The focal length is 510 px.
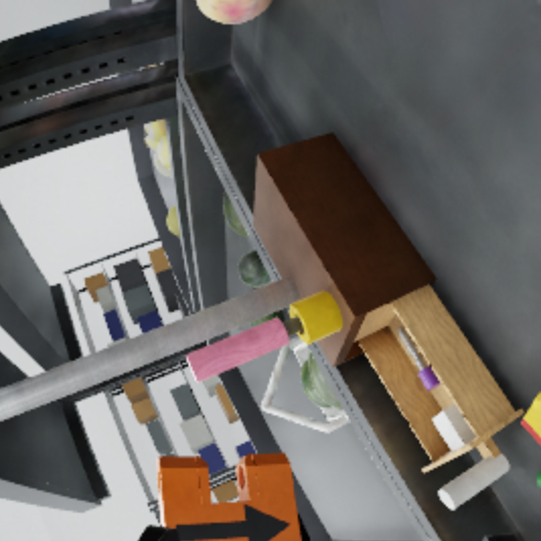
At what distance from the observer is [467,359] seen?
1.164ft

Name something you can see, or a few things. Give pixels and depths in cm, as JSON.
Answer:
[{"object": "orange block", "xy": [262, 489], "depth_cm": 23.2}]

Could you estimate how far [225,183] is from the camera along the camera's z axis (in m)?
0.618

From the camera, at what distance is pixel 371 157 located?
414 millimetres

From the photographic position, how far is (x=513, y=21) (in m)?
0.223

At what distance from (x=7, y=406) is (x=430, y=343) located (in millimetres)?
355

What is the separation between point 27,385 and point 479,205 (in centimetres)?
38.7

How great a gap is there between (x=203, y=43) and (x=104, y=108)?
19.2 centimetres

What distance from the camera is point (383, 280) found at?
0.382 meters

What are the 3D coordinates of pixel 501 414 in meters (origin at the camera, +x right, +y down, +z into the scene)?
(0.163, 0.107, 0.333)

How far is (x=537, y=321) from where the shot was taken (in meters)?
0.292

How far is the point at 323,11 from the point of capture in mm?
399

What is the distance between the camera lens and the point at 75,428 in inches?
58.31

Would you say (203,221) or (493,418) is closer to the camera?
(493,418)

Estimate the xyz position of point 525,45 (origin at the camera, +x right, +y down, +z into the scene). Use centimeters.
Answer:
(12.9, -11.7, 22.2)

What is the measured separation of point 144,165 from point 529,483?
1.850 m

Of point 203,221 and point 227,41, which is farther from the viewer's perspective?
point 203,221

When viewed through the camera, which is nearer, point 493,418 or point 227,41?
point 493,418
